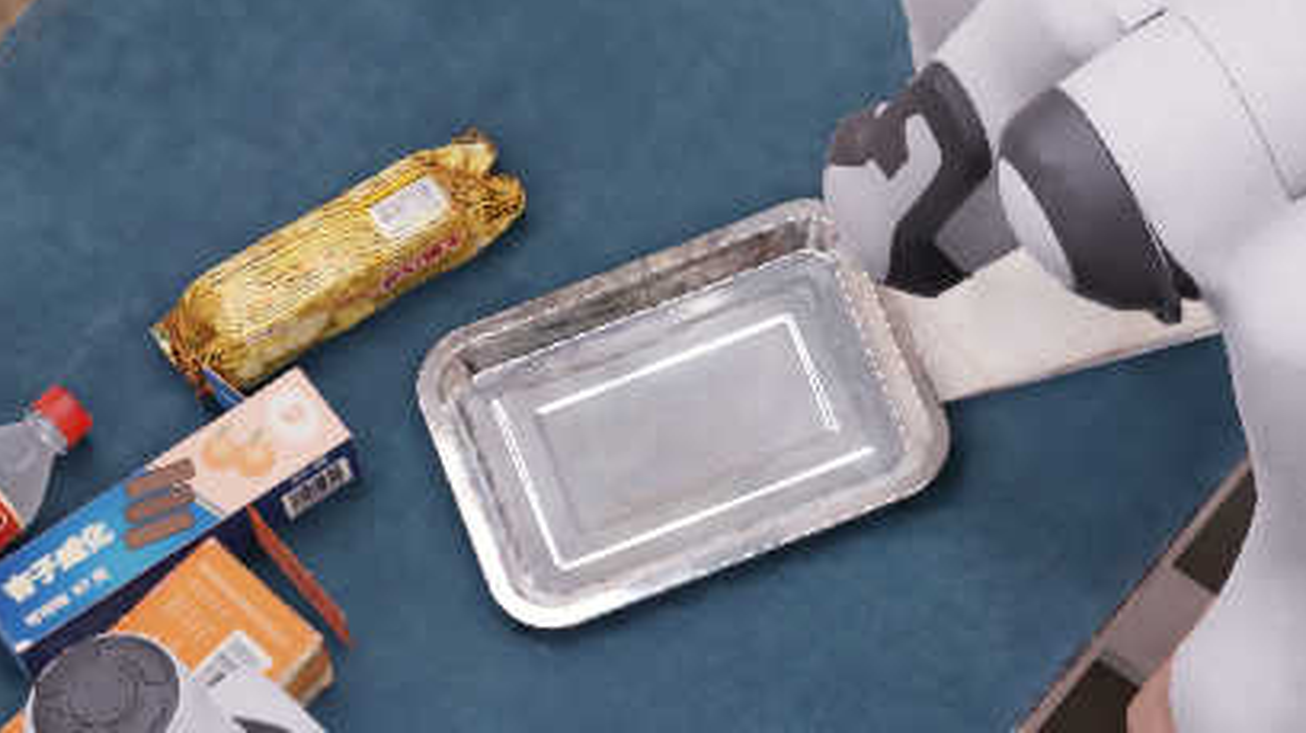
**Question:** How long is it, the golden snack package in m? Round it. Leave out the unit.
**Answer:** 0.2

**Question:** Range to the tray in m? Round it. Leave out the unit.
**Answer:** 4.4

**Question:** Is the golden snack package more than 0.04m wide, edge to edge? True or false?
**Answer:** true

